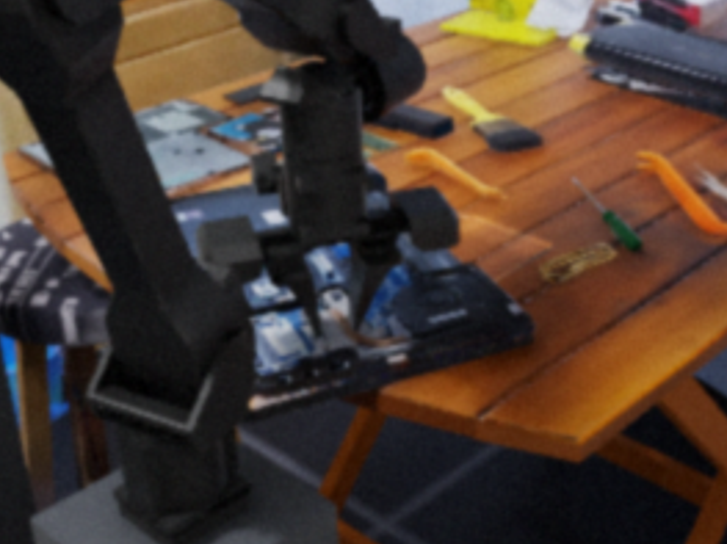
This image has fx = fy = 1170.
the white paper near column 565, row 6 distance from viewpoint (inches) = 64.2
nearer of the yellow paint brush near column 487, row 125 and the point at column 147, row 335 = point at column 147, row 335
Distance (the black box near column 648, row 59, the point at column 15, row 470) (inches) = 33.3
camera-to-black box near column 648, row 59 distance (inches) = 55.0
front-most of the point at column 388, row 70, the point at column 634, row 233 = point at column 388, row 70
